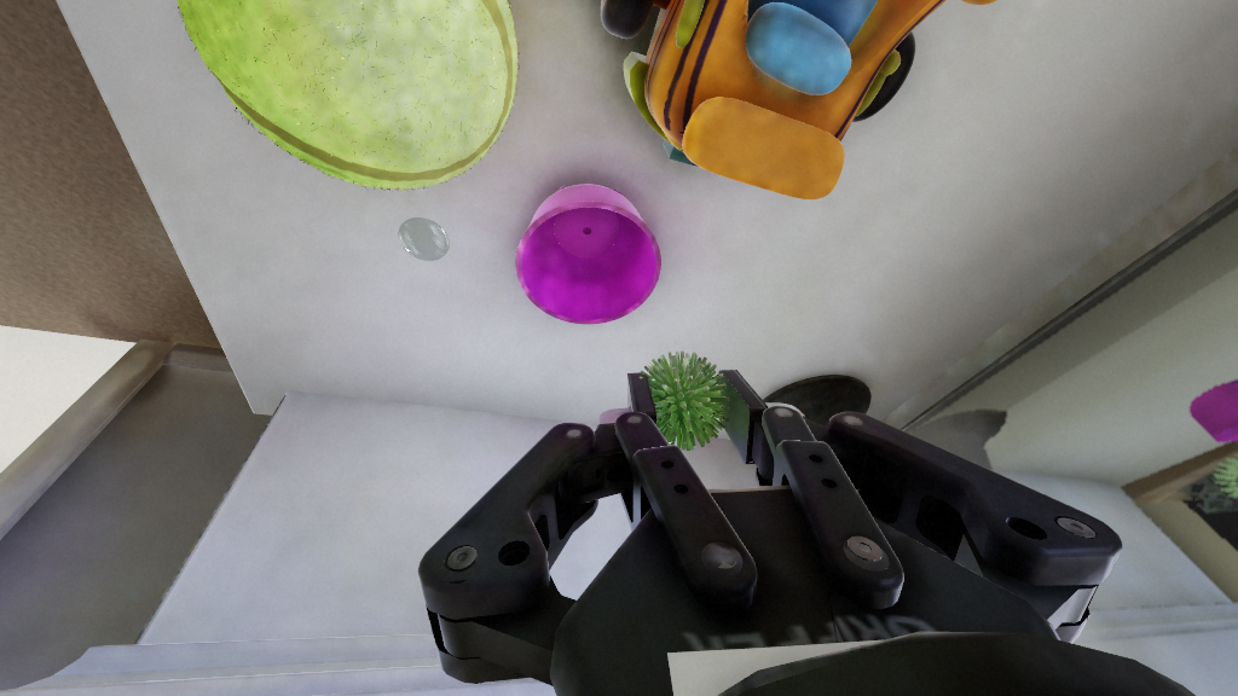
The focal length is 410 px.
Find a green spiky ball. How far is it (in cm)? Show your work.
Pixel: (687, 392)
Opposite edges: (674, 351), (704, 445)
Size in the image = √((704 - 674)² + (445 - 351)²) = 99 px
Physical size ≈ 4.0 cm
Depth = focal length · physical size / size in the image = 410 · 4.0 / 99 = 16.6 cm
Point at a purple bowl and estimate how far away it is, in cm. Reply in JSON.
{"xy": [608, 244], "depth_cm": 19.5}
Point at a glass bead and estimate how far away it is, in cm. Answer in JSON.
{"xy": [418, 245], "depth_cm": 17.8}
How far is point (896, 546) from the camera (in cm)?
8.0
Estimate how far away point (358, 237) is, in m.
0.184
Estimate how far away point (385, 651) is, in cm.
17.8
